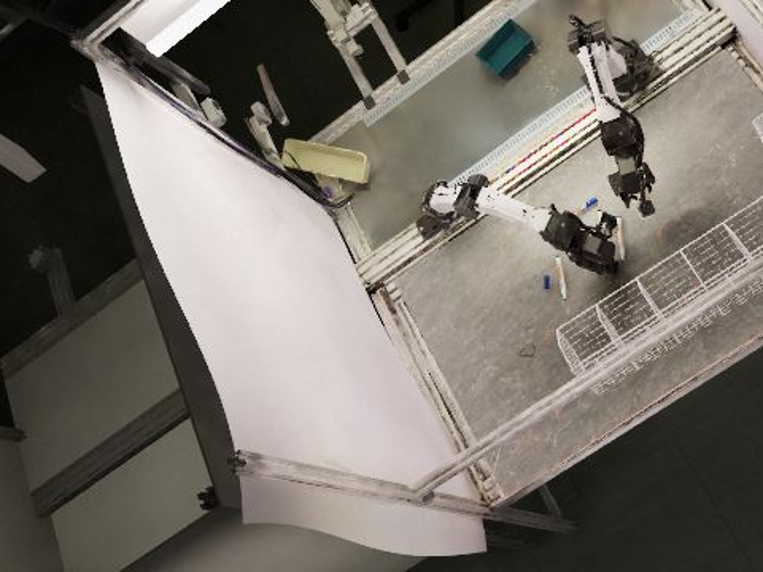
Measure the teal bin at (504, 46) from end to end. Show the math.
Actual size ~ 15.2 cm
Endpoints: (488, 68), (524, 30)
Size in pixels = sqrt((524 - 488)**2 + (68 - 30)**2) = 52 px
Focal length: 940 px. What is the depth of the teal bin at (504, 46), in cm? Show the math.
Distance from the camera = focal length * actual size / size in pixels = 940 * 15.2 / 52 = 274.8 cm
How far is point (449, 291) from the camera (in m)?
2.603
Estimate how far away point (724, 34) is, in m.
2.501
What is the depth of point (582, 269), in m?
2.461
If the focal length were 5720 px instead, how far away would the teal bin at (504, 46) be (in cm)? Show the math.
Distance from the camera = focal length * actual size / size in pixels = 5720 * 15.2 / 52 = 1672.0 cm
